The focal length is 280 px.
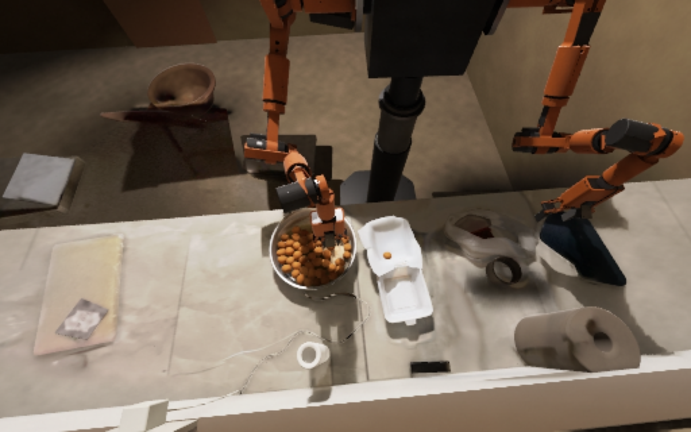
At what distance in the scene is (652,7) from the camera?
3.891ft

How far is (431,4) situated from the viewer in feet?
2.076

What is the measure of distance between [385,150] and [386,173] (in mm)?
141

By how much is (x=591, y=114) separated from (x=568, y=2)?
3.687 feet

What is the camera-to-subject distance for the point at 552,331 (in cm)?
64.3

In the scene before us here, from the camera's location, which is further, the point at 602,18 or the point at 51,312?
the point at 602,18

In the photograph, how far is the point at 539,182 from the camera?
6.310ft

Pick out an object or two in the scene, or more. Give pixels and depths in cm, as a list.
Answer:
- white foam takeaway box (412, 303): 83.3 cm
- plastic carrier bag (524, 242): 86.1 cm
- dark blue slab (570, 236): 91.1 cm
- silver metal bowl (288, 218): 90.4 cm
- large white paper roll (593, 327): 60.2 cm
- tape roll (512, 261): 85.1 cm

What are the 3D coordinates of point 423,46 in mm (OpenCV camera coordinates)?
(201, -438, 721)

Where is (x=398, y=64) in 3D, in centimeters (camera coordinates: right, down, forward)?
(14.6, -41.5, 76.3)

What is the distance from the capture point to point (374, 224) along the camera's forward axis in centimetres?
89.1

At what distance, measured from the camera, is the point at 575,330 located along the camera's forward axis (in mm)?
600

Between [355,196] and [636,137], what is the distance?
1.298 metres

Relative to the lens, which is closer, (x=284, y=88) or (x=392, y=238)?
(x=284, y=88)

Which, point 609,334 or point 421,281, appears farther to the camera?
point 421,281

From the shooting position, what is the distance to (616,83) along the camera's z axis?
1.360 meters

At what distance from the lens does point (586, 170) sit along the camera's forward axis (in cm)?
155.7

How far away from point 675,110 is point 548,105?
0.879 metres
